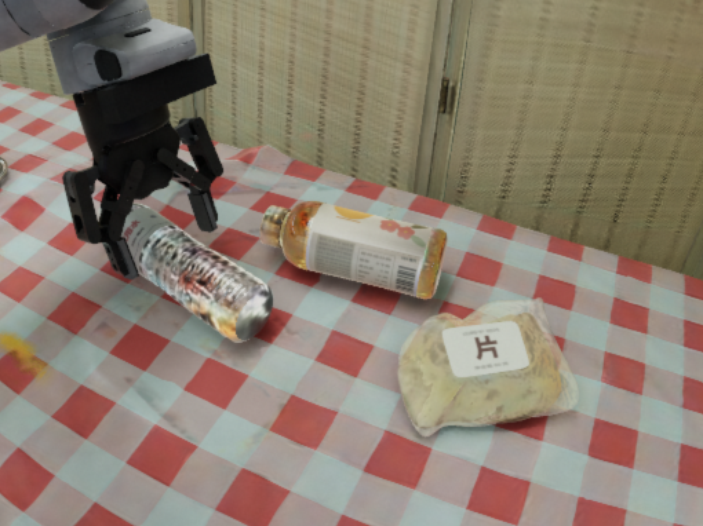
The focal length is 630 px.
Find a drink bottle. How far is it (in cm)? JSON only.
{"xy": [305, 229], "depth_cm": 56.5}
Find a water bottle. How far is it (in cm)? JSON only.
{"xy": [193, 282], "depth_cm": 50.6}
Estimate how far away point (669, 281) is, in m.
0.638
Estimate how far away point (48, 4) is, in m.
0.339
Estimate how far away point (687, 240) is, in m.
0.931
